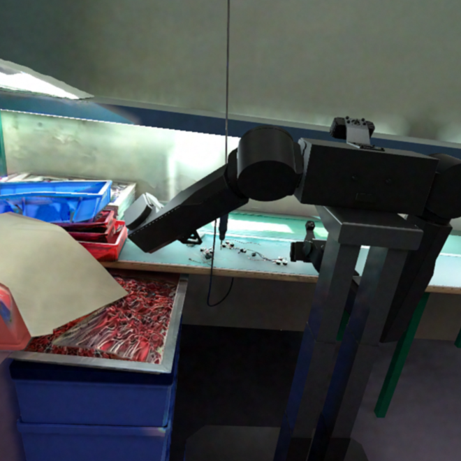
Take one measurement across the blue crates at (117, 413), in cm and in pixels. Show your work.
Physical size ≈ 38.0 cm
Endpoints: (20, 413), (173, 413)
Size in the image = 173 − 20 = 153 px
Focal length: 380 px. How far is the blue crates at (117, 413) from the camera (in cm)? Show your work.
Distance from the camera = focal length × physical size ÷ size in the image = 380 × 38.0 ÷ 153 = 94.4 cm
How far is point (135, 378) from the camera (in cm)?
90.9
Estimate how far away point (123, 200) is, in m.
1.63
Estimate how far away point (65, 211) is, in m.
1.19
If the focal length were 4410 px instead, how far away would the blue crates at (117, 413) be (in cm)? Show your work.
Distance from the camera = focal length × physical size ÷ size in the image = 4410 × 38.0 ÷ 153 = 1095.3 cm
